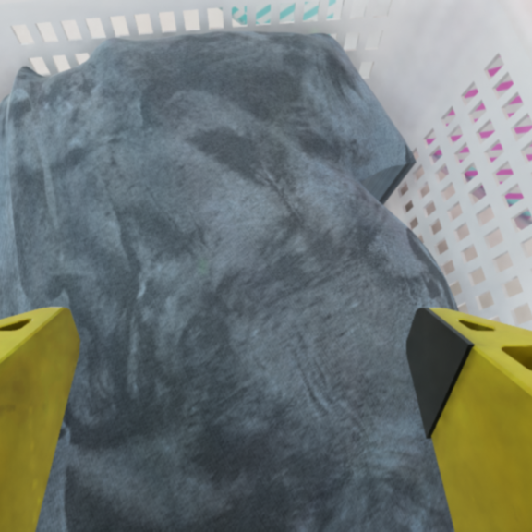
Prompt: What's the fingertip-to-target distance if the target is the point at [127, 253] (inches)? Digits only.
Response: 2.3

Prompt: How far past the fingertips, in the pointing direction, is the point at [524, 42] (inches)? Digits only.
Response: 4.1

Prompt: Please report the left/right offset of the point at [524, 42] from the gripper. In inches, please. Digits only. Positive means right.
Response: +4.2

